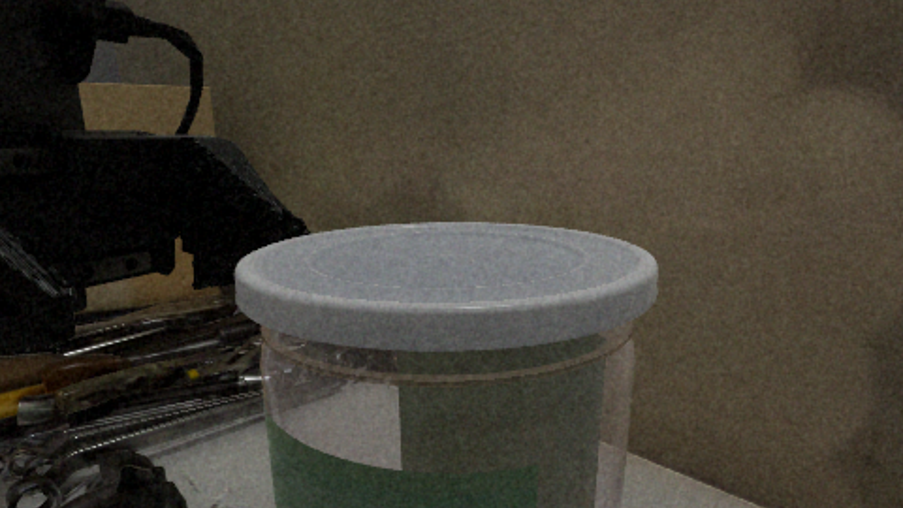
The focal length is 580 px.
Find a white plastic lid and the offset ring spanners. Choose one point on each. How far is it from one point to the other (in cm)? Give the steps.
White plastic lid: pixel (540, 271), depth ≈ 11.4 cm
Offset ring spanners: pixel (153, 439), depth ≈ 39.6 cm
Difference in the image plane ≈ 24.1 cm
Depth difference = 39.6 − 11.4 = 28.2 cm
Straight-line distance = √(difference in the image plane² + depth difference²) = √(24.1² + 28.2²) = 37.1 cm
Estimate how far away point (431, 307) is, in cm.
8.7
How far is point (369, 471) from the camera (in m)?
0.100
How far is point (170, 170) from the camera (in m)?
0.250
